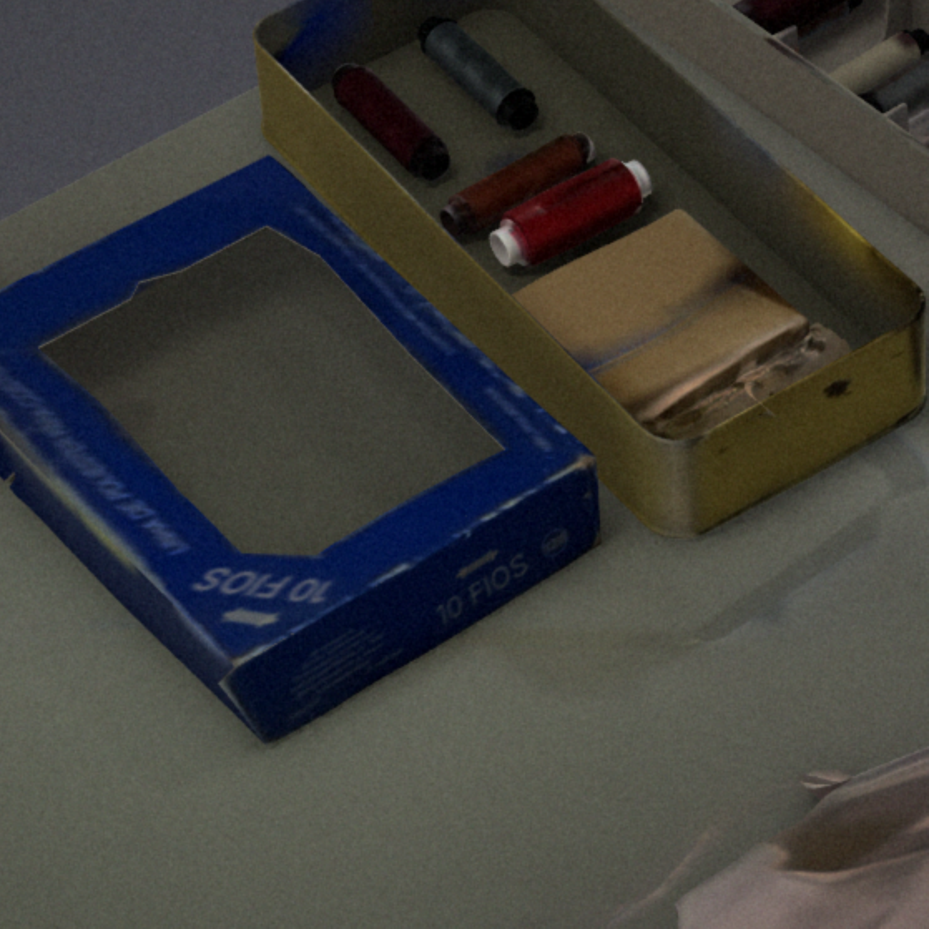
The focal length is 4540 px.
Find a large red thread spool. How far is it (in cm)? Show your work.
Pixel: (525, 223)
Endpoints: (493, 252), (647, 175)
Size in pixels = sqrt((647 - 493)^2 + (252 - 175)^2) = 172 px
Real size: about 6.0 cm
Distance from the camera = focal length * real size / size in pixels = 4540 * 6.0 / 172 = 158.4 cm
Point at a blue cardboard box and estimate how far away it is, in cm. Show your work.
Pixel: (396, 471)
Endpoints: (106, 587), (409, 284)
Size in pixels = sqrt((409 - 106)^2 + (587 - 284)^2) = 429 px
Real size: about 14.7 cm
Distance from the camera = focal length * real size / size in pixels = 4540 * 14.7 / 429 = 155.6 cm
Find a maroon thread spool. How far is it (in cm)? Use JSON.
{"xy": [381, 100], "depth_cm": 159.4}
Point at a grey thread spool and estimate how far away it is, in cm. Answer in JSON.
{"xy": [499, 98], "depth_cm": 159.3}
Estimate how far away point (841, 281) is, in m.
1.509
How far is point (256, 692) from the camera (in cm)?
139.2
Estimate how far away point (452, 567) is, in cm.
141.7
